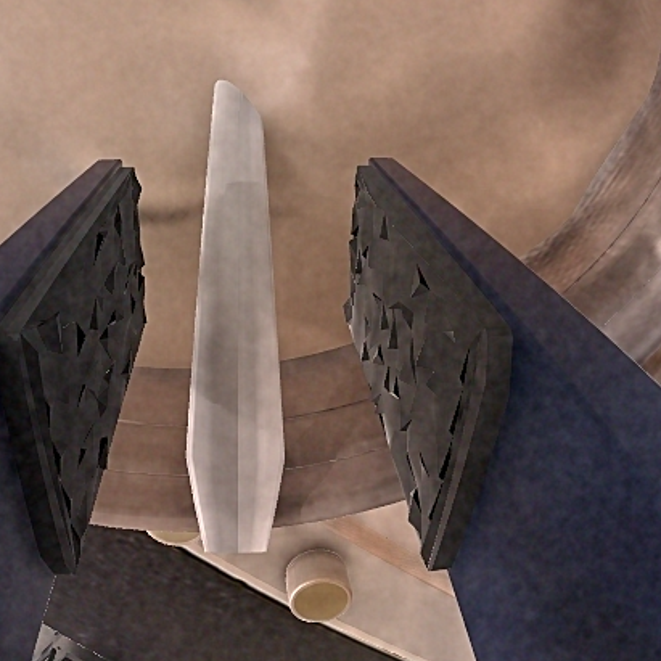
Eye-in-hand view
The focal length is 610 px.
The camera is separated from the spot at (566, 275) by twelve centimetres.
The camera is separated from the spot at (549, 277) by twelve centimetres.
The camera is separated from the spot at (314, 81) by eleven centimetres.
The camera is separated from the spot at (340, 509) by nine centimetres.
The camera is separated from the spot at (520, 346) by four centimetres.
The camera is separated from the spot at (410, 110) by eleven centimetres.
